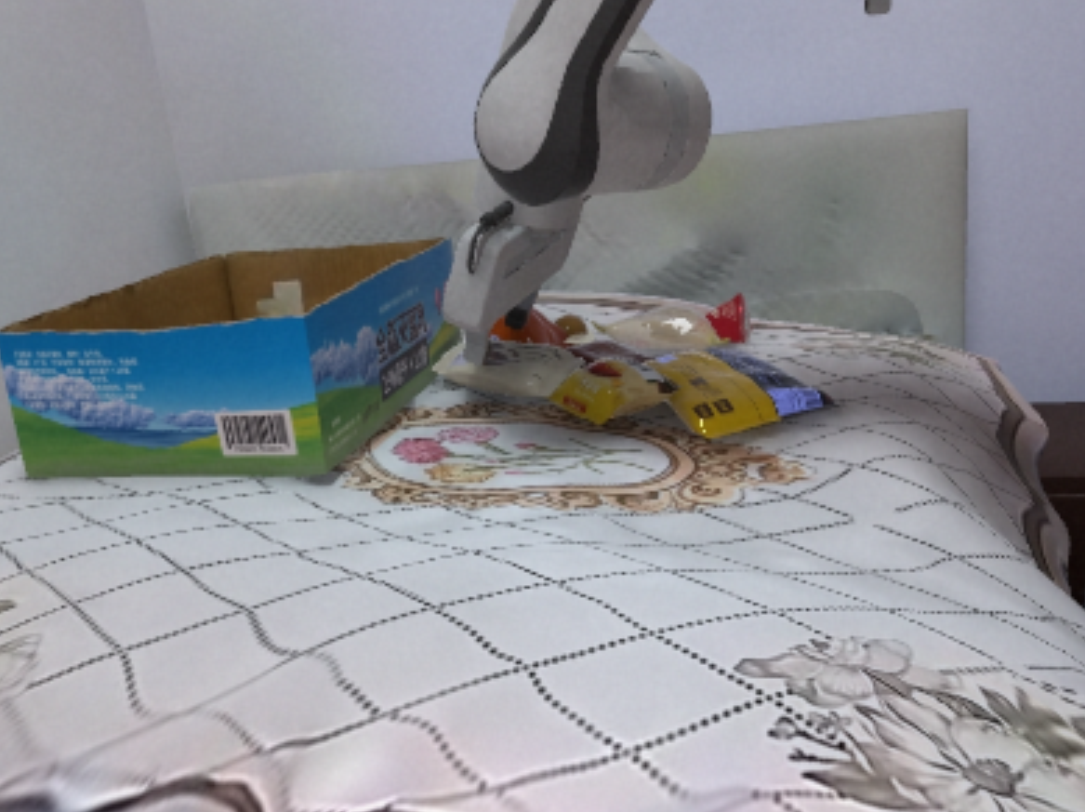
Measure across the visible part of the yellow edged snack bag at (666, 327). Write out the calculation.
Real size ≈ 11.0 cm
Endpoints: (594, 327), (714, 327)
Size in the image = 714 - 594 = 120 px
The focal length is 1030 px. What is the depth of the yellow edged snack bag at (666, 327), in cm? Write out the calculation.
Distance from the camera = focal length * real size / size in the image = 1030 * 11.0 / 120 = 94.4 cm
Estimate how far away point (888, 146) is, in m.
1.812
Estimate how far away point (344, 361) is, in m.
0.729
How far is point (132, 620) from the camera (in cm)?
54.6
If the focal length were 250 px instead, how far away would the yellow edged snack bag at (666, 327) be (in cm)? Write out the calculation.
Distance from the camera = focal length * real size / size in the image = 250 * 11.0 / 120 = 22.9 cm
